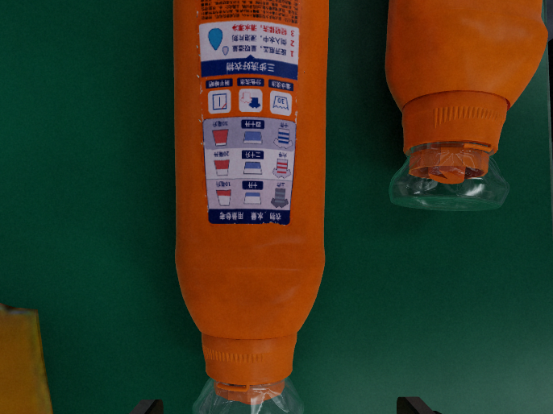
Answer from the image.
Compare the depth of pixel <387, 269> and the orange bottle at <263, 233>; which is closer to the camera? orange bottle at <263, 233>
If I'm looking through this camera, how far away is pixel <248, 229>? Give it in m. 0.192
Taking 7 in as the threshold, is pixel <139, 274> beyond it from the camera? Yep.
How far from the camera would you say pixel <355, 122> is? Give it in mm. 267
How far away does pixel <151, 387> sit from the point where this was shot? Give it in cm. 24.2
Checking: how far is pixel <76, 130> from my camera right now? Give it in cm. 26.0
